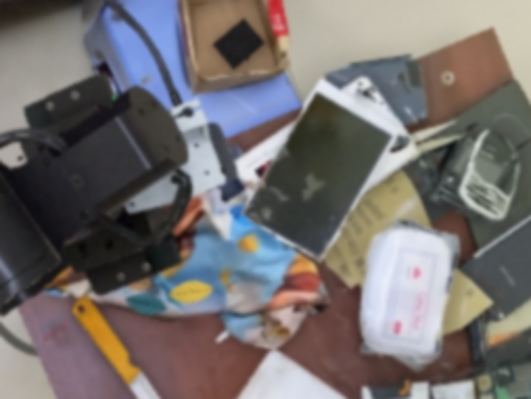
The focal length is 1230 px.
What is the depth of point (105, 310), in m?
1.219
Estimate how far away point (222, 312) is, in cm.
125.0
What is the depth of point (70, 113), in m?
0.859
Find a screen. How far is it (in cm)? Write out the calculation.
Location: (329, 163)
Edges: (279, 239), (360, 104)
Span in the image = sqrt((360 - 279)^2 + (239 - 104)^2) = 157 px
Actual span: about 16.9 cm
Depth = focal length * actual span / span in the image = 1230 * 16.9 / 157 = 132.4 cm
